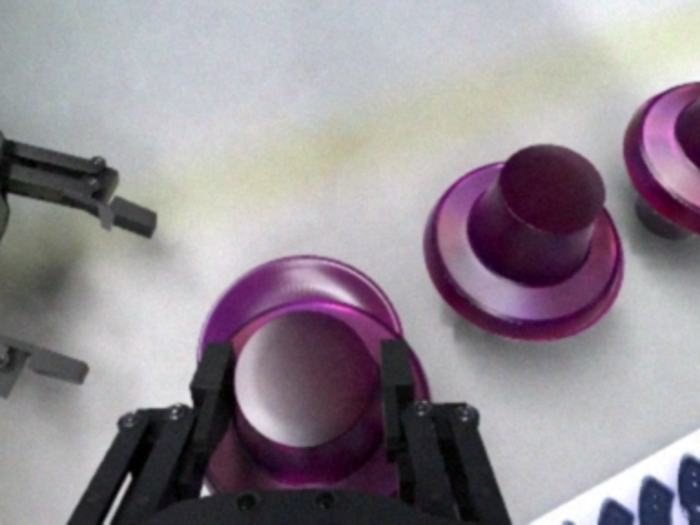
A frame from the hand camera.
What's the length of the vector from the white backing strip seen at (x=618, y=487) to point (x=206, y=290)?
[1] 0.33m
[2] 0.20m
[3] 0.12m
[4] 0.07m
[2] 0.20m
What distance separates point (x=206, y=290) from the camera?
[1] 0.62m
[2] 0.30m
[2] 0.30m
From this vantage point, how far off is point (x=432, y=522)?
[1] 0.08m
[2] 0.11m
[2] 0.11m
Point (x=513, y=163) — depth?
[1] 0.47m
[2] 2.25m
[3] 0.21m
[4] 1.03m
[3] 0.21m
